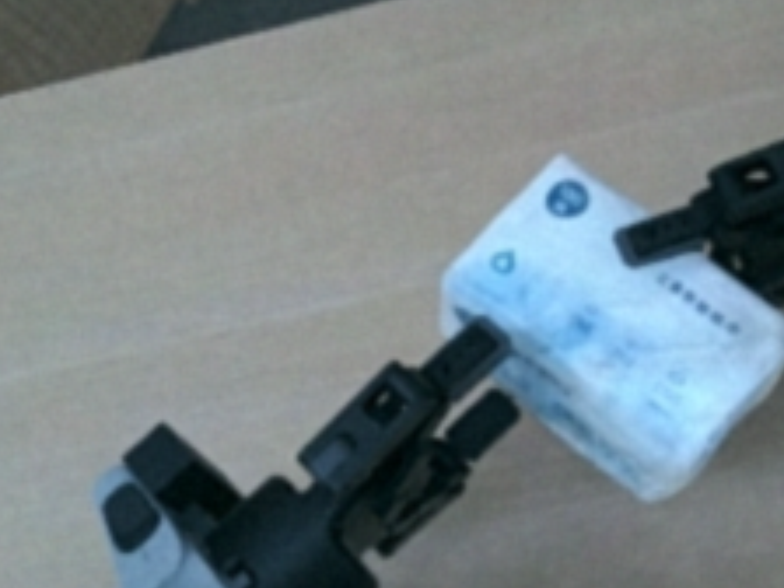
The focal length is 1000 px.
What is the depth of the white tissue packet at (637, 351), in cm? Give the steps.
Actual span ≈ 14.5 cm
Endpoints: (483, 232), (734, 425)
Apparent span = sqrt((734 - 483)^2 + (425 - 232)^2) = 317 px
Depth = focal length * actual span / apparent span = 1000 * 14.5 / 317 = 45.7 cm
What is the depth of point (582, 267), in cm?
46.1
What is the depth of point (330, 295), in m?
0.73
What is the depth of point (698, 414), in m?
0.43
